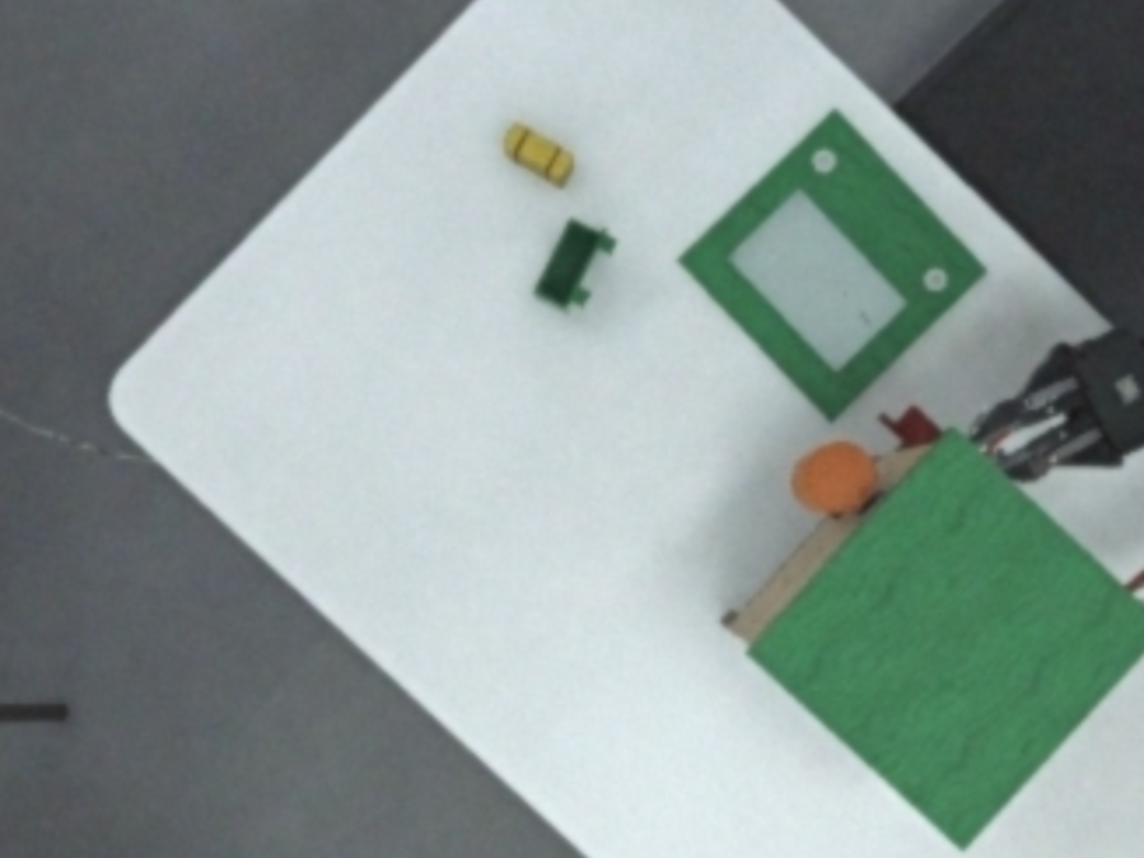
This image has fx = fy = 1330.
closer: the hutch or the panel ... hutch
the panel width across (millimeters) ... 175
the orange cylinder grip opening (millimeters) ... 56
